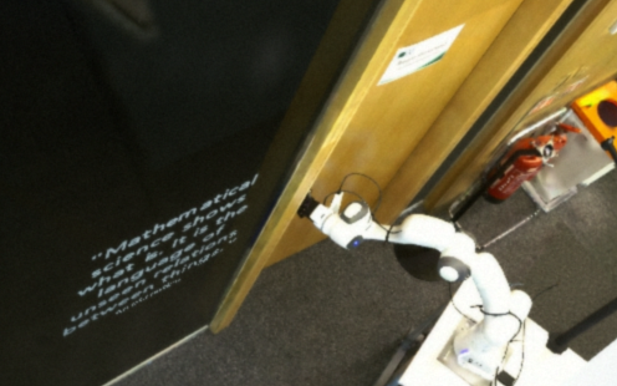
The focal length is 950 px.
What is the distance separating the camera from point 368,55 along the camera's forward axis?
2521 millimetres

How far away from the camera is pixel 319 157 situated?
297.9 cm

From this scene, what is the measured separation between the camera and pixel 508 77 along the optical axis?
3.632 m

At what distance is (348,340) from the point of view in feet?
14.703

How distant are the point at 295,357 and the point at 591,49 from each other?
1892 mm

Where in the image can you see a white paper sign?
[397, 66]

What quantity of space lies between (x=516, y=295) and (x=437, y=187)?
135.5 centimetres

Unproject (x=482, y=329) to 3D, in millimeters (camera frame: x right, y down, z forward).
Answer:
(639, 502, 3479)

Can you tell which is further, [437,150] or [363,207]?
[437,150]

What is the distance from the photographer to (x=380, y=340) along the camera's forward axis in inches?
178.23

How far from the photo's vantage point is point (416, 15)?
2.910m

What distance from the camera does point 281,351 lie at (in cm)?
436.1

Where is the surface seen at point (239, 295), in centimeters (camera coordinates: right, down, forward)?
(-28.6, 42.6, 395.3)

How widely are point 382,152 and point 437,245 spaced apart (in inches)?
28.28

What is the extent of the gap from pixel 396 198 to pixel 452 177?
0.369 meters

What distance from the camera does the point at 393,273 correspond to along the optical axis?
185.94 inches

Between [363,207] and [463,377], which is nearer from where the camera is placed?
[363,207]

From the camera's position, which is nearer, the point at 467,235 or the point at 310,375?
the point at 467,235
